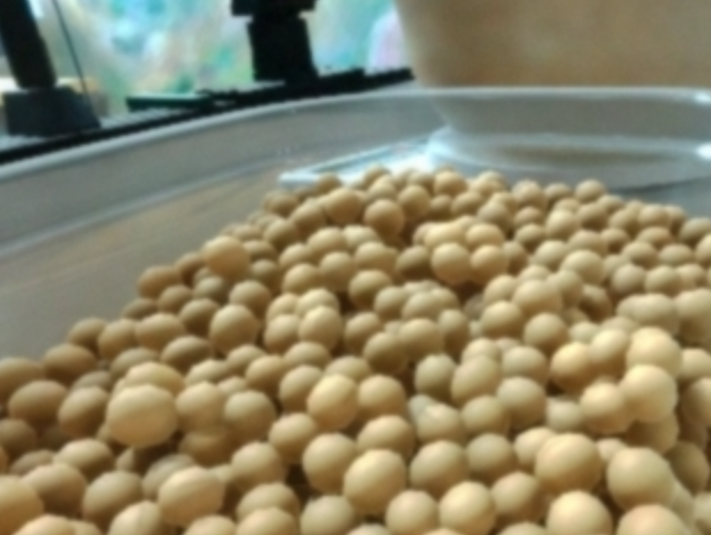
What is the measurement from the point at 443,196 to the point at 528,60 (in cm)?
10.7

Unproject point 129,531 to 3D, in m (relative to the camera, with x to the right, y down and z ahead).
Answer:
(-0.022, 0.027, 0.067)

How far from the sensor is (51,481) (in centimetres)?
7.2

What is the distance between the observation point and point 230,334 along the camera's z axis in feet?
0.308

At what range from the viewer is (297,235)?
0.116 m

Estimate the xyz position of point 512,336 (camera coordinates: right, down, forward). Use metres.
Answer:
(0.023, 0.010, 0.087)

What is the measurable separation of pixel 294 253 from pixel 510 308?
39 millimetres

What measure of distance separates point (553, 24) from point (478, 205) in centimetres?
11.0

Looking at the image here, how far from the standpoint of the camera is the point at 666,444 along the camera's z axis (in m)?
0.067

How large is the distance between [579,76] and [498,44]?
2.9cm

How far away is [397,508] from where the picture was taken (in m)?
0.063

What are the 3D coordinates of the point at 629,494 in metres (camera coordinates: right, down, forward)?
(0.028, 0.023, 0.057)

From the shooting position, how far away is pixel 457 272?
99 mm

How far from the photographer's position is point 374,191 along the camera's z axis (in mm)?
119

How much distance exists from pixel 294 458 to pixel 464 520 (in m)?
0.023

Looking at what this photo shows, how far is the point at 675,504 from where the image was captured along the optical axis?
58mm

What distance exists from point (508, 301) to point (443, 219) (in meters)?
0.032

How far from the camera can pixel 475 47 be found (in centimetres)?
21.4
